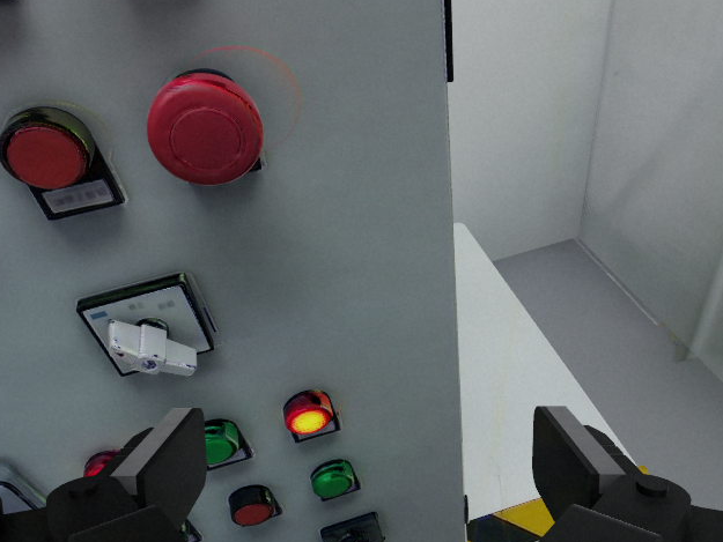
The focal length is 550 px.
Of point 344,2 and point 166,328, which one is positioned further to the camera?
point 166,328

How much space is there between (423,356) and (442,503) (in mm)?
202

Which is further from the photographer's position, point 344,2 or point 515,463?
point 515,463

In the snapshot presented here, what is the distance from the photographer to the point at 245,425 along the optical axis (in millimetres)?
355

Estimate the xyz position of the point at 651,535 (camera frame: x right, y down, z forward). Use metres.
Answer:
(0.040, 0.037, 0.076)

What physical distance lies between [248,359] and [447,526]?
1.027 ft

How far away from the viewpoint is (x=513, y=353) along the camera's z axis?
82.4 centimetres

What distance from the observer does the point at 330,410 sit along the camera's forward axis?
0.35 m

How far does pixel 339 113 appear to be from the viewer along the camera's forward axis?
243 millimetres

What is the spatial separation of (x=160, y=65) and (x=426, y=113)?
115 millimetres

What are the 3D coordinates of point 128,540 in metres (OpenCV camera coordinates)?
(-0.032, 0.038, 0.077)

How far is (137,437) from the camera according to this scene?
5.20 inches

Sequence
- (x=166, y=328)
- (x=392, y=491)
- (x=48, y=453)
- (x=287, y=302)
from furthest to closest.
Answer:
(x=392, y=491), (x=48, y=453), (x=287, y=302), (x=166, y=328)

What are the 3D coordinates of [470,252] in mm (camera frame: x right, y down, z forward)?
(200, -34, 1013)

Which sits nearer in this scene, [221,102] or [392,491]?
[221,102]

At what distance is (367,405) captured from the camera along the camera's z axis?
375 millimetres

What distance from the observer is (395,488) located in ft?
1.48

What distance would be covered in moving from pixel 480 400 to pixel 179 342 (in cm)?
56.5

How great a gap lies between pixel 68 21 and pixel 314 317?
18.1 centimetres

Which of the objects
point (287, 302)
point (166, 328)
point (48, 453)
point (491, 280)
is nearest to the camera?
point (166, 328)

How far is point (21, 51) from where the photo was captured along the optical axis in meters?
0.20

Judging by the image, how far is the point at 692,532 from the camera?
9.3 cm

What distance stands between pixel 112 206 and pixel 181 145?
63 mm
